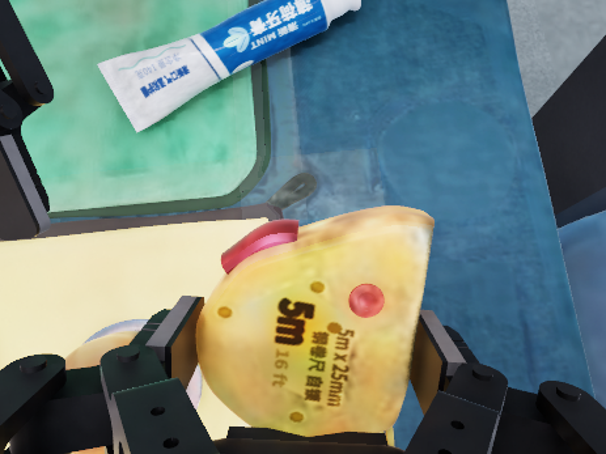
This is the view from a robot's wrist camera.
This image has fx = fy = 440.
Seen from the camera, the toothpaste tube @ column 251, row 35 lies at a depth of 32 centimeters.
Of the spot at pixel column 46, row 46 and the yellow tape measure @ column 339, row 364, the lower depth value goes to the yellow tape measure @ column 339, row 364.
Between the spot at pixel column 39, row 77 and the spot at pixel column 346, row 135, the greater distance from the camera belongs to the spot at pixel column 346, row 135.
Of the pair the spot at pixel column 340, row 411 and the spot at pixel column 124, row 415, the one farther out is the spot at pixel column 340, row 411.
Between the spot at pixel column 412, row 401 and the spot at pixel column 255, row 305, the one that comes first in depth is the spot at pixel column 255, row 305.
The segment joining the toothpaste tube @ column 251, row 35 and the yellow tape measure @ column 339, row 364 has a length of 26 centimeters.
